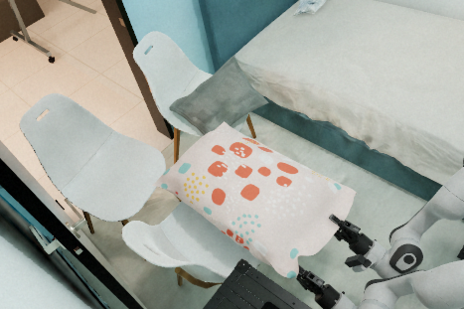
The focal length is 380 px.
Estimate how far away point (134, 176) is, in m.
1.865
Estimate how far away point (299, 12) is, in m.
2.525
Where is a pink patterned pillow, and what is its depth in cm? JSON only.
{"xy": [224, 173], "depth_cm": 144.7}
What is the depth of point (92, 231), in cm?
217.3
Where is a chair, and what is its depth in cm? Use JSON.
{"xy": [107, 158], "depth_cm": 198.2}
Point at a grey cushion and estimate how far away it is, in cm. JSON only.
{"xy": [225, 90], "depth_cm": 193.9}
